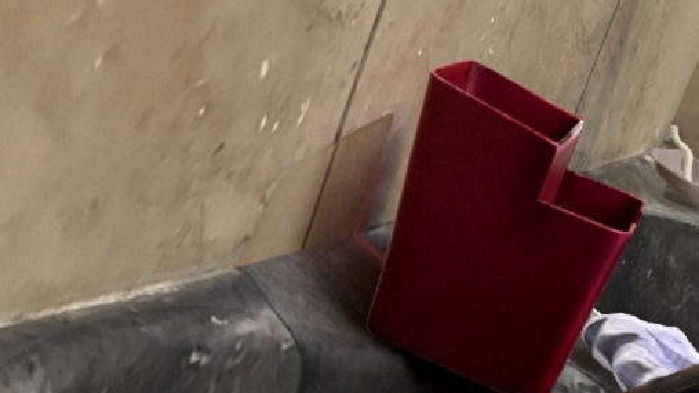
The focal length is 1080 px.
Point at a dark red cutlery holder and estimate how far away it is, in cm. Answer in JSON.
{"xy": [495, 236], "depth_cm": 46.4}
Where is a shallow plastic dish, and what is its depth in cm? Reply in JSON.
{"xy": [672, 166], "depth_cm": 105.0}
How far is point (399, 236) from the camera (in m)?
0.48
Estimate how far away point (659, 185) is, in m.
1.03
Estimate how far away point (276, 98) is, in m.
0.44
